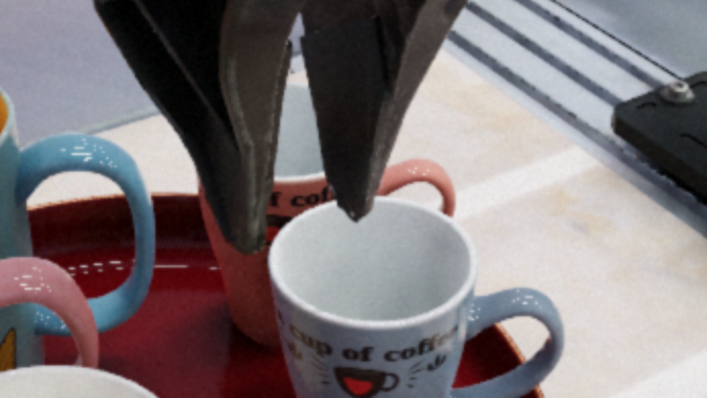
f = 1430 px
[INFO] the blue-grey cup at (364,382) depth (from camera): 45.9 centimeters
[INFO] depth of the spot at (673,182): 67.3 centimeters
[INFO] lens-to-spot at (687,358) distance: 56.7 centimeters
